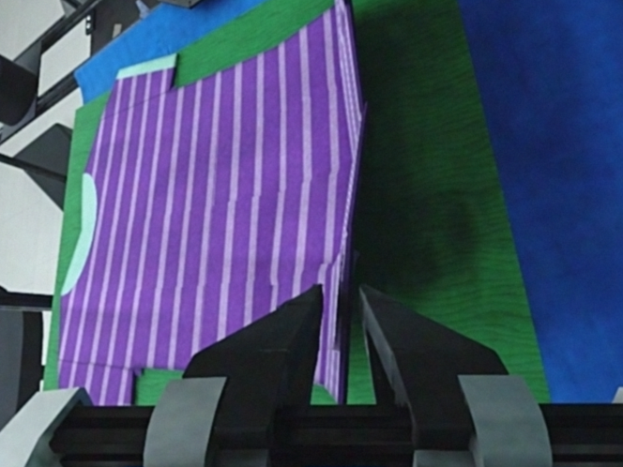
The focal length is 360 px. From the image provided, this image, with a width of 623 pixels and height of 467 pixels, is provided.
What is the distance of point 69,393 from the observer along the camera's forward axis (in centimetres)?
8.9

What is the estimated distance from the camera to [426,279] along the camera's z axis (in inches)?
9.04

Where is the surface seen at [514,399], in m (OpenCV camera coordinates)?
(0.040, 0.033, 0.070)

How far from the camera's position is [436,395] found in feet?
0.237

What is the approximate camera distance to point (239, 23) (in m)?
0.381

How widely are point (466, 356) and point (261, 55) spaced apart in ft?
1.112

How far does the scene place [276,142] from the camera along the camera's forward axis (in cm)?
31.3

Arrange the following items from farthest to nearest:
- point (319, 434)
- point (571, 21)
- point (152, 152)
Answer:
point (152, 152) → point (571, 21) → point (319, 434)

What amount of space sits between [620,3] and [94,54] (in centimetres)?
73.7

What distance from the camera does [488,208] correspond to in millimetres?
222

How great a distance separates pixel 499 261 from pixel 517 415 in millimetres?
163

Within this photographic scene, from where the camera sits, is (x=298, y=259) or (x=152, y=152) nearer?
(x=298, y=259)

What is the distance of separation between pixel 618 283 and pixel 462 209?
0.131 meters

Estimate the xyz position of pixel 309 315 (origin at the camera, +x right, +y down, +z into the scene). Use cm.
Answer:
(-0.1, 2.8, 12.3)

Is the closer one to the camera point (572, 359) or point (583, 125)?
point (572, 359)

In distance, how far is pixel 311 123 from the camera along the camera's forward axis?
29.3 centimetres

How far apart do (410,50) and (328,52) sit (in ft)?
0.208

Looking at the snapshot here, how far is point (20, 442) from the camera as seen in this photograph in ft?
0.256

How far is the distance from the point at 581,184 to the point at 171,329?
1.164 ft

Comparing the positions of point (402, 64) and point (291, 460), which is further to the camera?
point (402, 64)

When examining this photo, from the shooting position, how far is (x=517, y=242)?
0.932 feet

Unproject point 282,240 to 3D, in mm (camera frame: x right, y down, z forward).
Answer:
(-22, 6, 281)

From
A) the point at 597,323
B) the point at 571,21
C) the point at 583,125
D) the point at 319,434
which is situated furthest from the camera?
the point at 571,21
